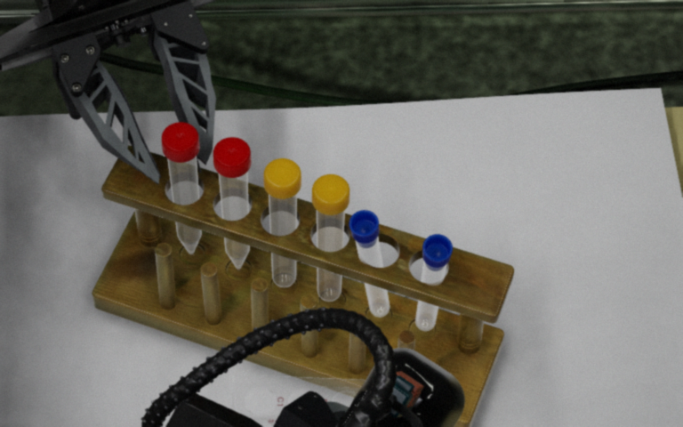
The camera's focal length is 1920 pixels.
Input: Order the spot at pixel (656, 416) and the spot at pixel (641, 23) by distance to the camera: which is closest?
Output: the spot at pixel (656, 416)
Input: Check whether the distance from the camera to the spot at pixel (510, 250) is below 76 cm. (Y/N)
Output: N
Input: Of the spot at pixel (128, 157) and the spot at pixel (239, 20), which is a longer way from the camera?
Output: the spot at pixel (239, 20)
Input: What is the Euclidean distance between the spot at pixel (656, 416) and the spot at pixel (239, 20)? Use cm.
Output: 103.6 cm
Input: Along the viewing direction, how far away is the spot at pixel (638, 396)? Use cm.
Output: 113.5 cm
